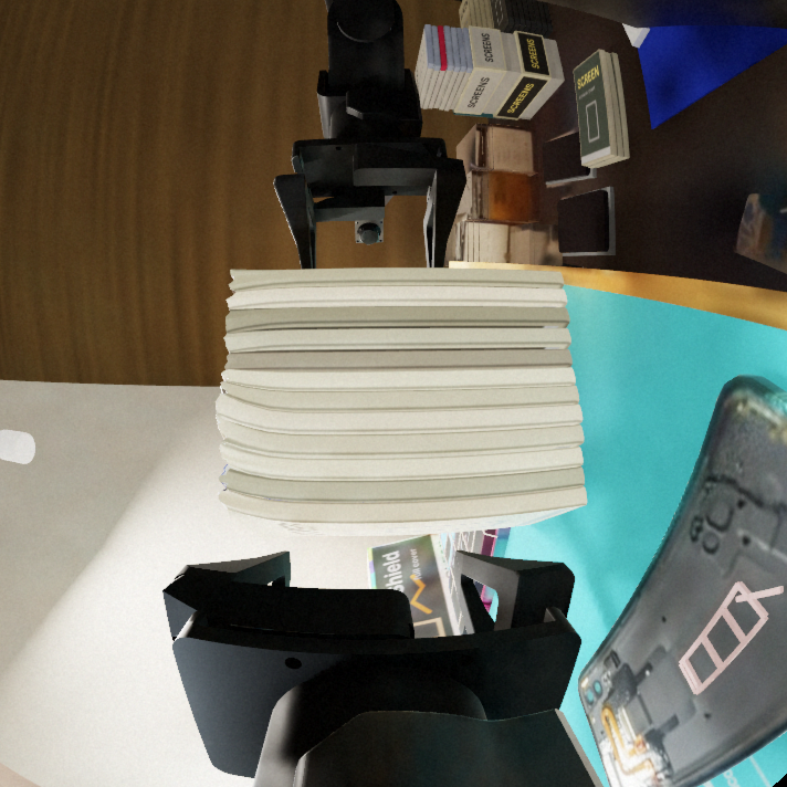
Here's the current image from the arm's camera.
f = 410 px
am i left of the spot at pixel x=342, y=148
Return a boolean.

false

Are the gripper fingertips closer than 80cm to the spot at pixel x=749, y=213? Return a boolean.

true

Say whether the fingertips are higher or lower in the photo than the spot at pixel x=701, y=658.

higher

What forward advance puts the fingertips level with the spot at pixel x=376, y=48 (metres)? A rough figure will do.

0.07m

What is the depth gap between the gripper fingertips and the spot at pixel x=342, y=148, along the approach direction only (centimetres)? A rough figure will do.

7cm

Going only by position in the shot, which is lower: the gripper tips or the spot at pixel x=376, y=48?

the gripper tips

